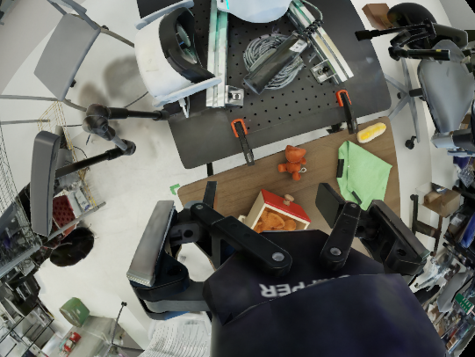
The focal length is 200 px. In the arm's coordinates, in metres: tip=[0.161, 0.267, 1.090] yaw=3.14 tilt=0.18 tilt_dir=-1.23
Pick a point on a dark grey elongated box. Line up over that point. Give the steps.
Dark grey elongated box: pixel (276, 63)
Where the gripper would land: (246, 137)
Error right in the picture ≈ 0.044 m
Error up in the picture ≈ 0.189 m
Picture right, in the arm's axes = (cos(yaw), sin(yaw)) = (cos(3.14), sin(3.14)) = (-1.000, 0.002)
Picture up, in the arm's axes = (-sin(yaw), cos(yaw)) = (-0.002, -1.000)
Move = error right * picture right + error up * picture up = 0.044 * (-1.000, 0.002) + 0.189 * (-0.002, -1.000) = (-0.044, -0.189) m
Goal = tip + move = (0.161, 0.267) + (-0.044, -0.189) = (0.117, 0.078) m
Distance to move = sqrt((-0.044)^2 + (-0.189)^2) = 0.194 m
Lined up before moving (within 0.02 m)? 0.194 >= 0.02, so no
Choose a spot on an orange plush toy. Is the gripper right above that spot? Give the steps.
Orange plush toy: pixel (294, 163)
Where the gripper would land: (246, 137)
Error right in the picture ≈ 0.099 m
Error up in the picture ≈ -0.024 m
Picture right, in the arm's axes = (cos(yaw), sin(yaw)) = (cos(3.14), sin(3.14)) = (-1.000, 0.002)
Picture up, in the arm's axes = (-sin(yaw), cos(yaw)) = (-0.002, -1.000)
Move = error right * picture right + error up * picture up = 0.099 * (-1.000, 0.002) + (-0.024) * (-0.002, -1.000) = (-0.099, 0.024) m
Goal = tip + move = (0.161, 0.267) + (-0.099, 0.024) = (0.062, 0.291) m
Distance to move = sqrt((-0.099)^2 + 0.024^2) = 0.102 m
Lined up (within 0.02 m)? 0.102 >= 0.02, so no
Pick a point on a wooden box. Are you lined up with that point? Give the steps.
Wooden box: pixel (298, 211)
Where the gripper would land: (246, 137)
Error right in the picture ≈ 0.107 m
Error up in the picture ≈ -0.126 m
Picture right, in the arm's axes = (cos(yaw), sin(yaw)) = (cos(3.14), sin(3.14)) = (-1.000, 0.002)
Picture up, in the arm's axes = (-sin(yaw), cos(yaw)) = (-0.002, -1.000)
Move = error right * picture right + error up * picture up = 0.107 * (-1.000, 0.002) + (-0.126) * (-0.002, -1.000) = (-0.107, 0.126) m
Goal = tip + move = (0.161, 0.267) + (-0.107, 0.126) = (0.054, 0.393) m
Distance to move = sqrt((-0.107)^2 + 0.126^2) = 0.165 m
Lined up (within 0.02 m)? 0.165 >= 0.02, so no
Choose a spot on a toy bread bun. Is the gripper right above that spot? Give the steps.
Toy bread bun: pixel (369, 132)
Where the gripper would land: (246, 137)
Error right in the picture ≈ 0.306 m
Error up in the picture ≈ 0.064 m
Picture right, in the arm's axes = (cos(yaw), sin(yaw)) = (cos(3.14), sin(3.14)) = (-1.000, 0.002)
Picture up, in the arm's axes = (-sin(yaw), cos(yaw)) = (-0.002, -1.000)
Move = error right * picture right + error up * picture up = 0.306 * (-1.000, 0.002) + 0.064 * (-0.002, -1.000) = (-0.306, -0.063) m
Goal = tip + move = (0.161, 0.267) + (-0.306, -0.063) = (-0.145, 0.204) m
Distance to move = sqrt((-0.306)^2 + (-0.063)^2) = 0.312 m
Lined up (within 0.02 m)? 0.312 >= 0.02, so no
